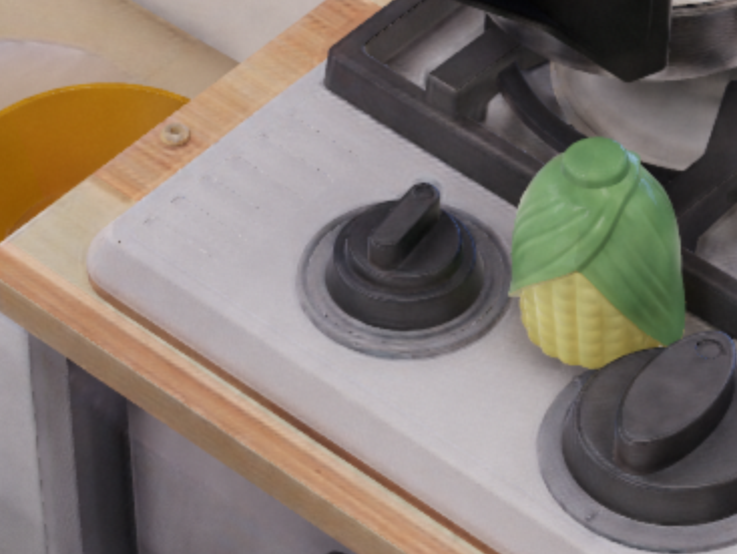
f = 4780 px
**Estimate how far from the lens the stove knob at (639, 446) is. No need to be exact.**
102 centimetres

**how far between the stove knob at (639, 446) and the spot at pixel (141, 470)
No need to be exact.**
20 centimetres

**What distance separates the spot at pixel (141, 470) from the camera? No need to be exact.**
118 centimetres

**How far apart are the spot at pixel (647, 199) and the spot at pixel (252, 430) in real space, point to point? No need to be exact.**
10 centimetres

